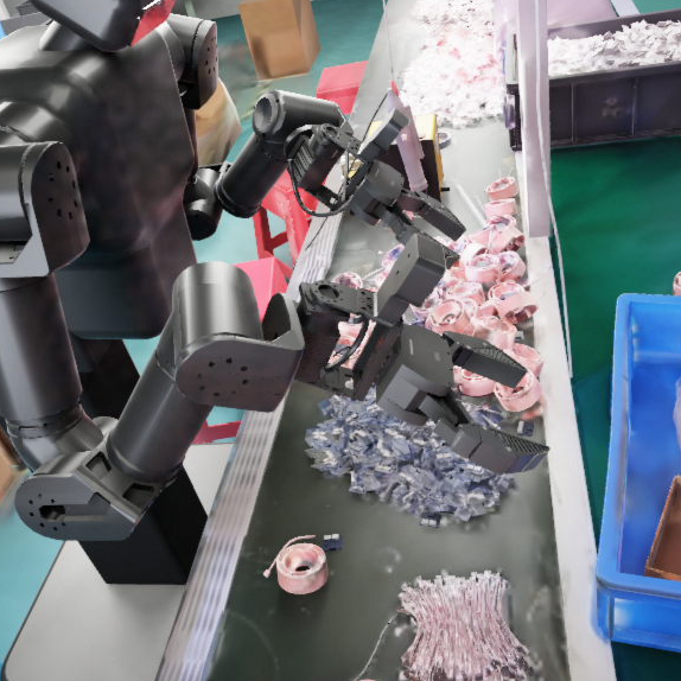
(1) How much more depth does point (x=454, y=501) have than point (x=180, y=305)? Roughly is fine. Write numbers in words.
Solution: Twenty-three centimetres.
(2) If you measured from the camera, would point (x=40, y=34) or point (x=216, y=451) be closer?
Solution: Point (x=40, y=34).
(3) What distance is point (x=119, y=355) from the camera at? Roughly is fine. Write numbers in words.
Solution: One hundred sixteen centimetres.
